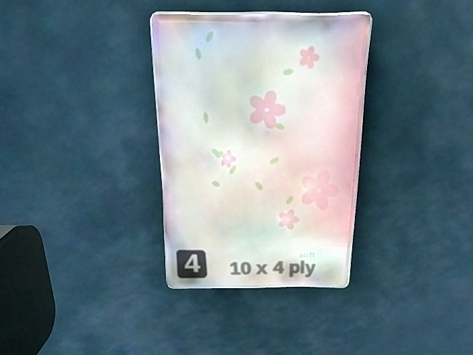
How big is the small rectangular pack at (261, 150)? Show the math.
True span ≈ 7.1 cm
Endpoints: (261, 11), (261, 287)
Apparent span = 287 - 11 = 276 px
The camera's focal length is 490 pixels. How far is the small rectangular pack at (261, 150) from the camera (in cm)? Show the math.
Depth = focal length · true span / apparent span = 490 · 7.1 / 276 = 12.6 cm
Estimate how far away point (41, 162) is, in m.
0.148
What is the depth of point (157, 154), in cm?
14.8
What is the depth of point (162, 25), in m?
0.112
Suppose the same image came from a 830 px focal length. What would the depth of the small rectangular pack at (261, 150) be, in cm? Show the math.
Depth = focal length · true span / apparent span = 830 · 7.1 / 276 = 21.4 cm
